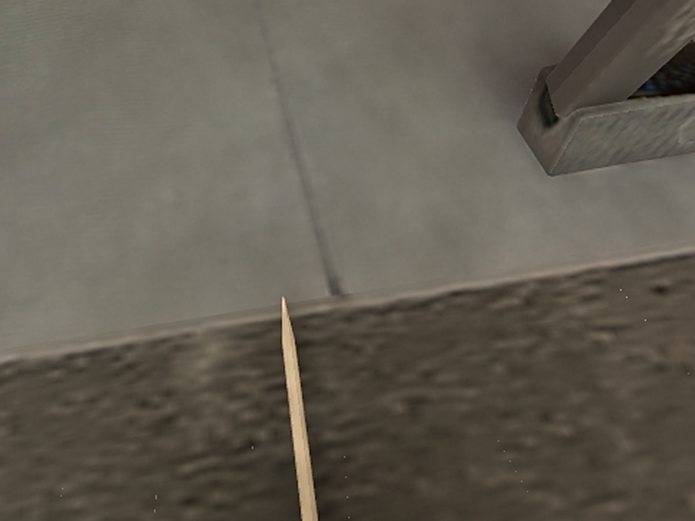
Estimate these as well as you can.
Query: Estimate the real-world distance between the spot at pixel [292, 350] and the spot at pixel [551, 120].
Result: Approximately 12.1 cm.
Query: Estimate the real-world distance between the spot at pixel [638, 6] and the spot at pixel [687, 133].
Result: Approximately 6.6 cm.
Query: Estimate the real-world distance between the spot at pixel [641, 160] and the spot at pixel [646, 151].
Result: Approximately 0.4 cm.
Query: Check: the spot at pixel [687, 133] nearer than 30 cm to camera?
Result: Yes.
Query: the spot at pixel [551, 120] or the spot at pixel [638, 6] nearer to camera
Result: The spot at pixel [638, 6].
